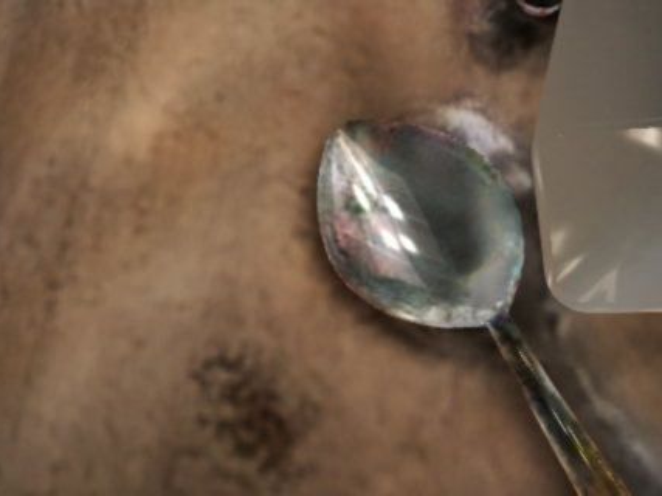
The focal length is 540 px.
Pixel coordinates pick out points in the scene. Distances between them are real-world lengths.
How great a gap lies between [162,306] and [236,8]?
0.084 m

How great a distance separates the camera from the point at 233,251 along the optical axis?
13.4 centimetres

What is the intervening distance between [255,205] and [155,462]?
65 millimetres

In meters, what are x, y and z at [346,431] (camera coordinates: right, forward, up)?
(0.003, 0.117, -0.040)

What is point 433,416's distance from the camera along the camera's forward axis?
114 millimetres

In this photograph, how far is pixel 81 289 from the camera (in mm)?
142

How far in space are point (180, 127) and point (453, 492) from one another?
4.38 inches

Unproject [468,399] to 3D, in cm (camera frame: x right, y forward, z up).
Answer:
(2.9, 11.3, -3.2)

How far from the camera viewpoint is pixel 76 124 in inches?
6.11

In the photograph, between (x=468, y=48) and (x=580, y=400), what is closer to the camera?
(x=580, y=400)

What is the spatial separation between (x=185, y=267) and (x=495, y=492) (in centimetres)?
8.7

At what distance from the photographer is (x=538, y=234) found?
0.117 metres

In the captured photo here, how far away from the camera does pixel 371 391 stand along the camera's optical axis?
4.65 inches

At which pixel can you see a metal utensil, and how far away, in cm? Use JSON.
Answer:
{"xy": [442, 248], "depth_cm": 11.7}

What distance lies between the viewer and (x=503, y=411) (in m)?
0.111

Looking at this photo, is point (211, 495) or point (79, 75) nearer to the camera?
point (211, 495)

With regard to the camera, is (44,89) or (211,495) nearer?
(211,495)

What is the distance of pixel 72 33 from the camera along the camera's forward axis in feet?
0.538
